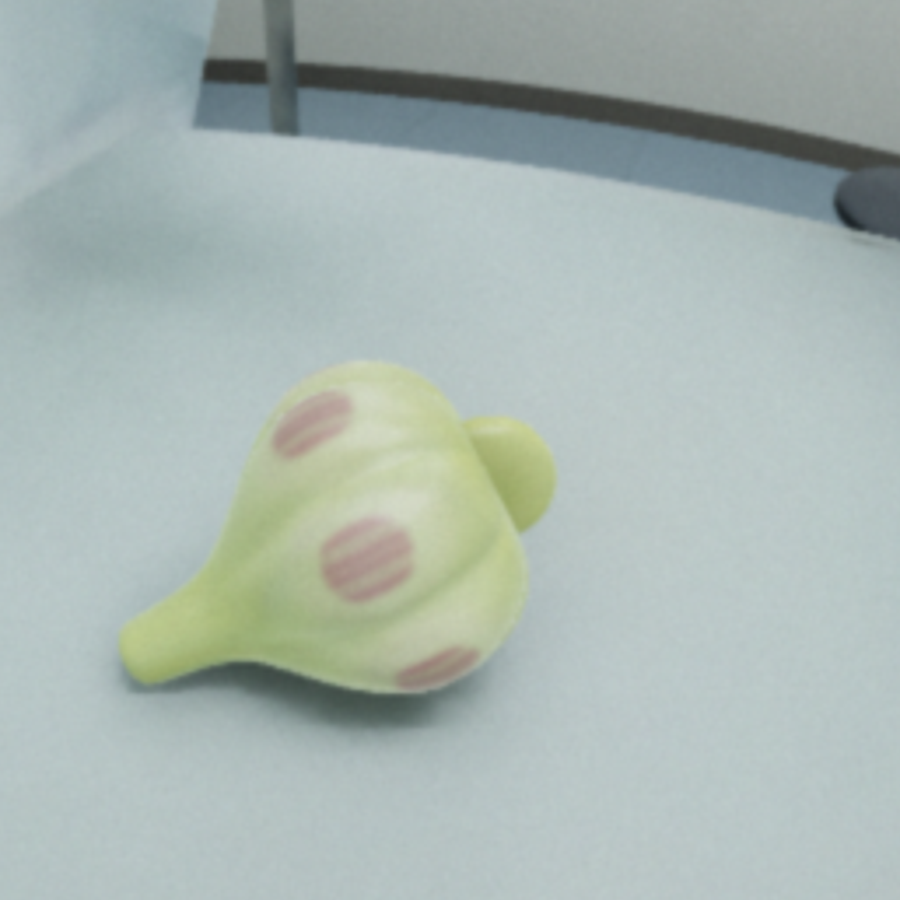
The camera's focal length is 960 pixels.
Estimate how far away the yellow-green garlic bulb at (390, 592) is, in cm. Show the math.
Real size ≈ 5.0 cm
Opposite edges: (237, 487), (486, 658)
Size in the image = √((486 − 237)² + (658 − 487)²) = 302 px
Distance = focal length × real size / size in the image = 960 × 5.0 / 302 = 15.9 cm
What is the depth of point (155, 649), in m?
0.17
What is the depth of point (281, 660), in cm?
16.3
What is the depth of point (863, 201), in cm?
103.3
